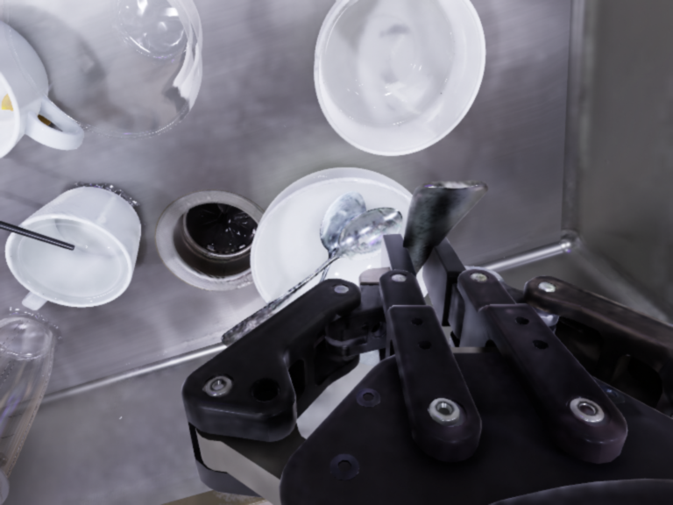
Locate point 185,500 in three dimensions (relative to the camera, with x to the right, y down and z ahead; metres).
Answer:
(-0.122, 0.201, 0.331)

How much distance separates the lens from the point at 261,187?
383 mm

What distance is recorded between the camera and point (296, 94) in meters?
0.338

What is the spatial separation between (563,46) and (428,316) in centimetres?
33.9

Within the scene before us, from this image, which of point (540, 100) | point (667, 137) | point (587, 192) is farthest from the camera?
point (587, 192)

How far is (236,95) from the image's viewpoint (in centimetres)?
33.2

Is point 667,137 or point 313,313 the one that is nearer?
point 313,313

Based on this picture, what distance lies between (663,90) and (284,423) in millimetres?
338

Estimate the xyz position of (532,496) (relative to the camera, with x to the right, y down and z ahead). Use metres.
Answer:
(0.020, 0.025, 0.042)

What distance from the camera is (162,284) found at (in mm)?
428

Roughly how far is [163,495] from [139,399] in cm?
12.3

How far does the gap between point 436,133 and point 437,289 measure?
17.7cm

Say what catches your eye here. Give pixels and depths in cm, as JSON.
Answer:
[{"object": "white mug", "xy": [115, 248], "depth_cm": 32.3}, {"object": "dark long utensil", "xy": [28, 233], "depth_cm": 29.6}]

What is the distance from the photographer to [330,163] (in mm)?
376

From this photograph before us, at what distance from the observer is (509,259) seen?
44.6 cm

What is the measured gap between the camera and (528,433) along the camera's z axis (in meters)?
0.076

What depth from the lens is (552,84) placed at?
349 millimetres

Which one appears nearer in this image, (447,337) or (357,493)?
(357,493)
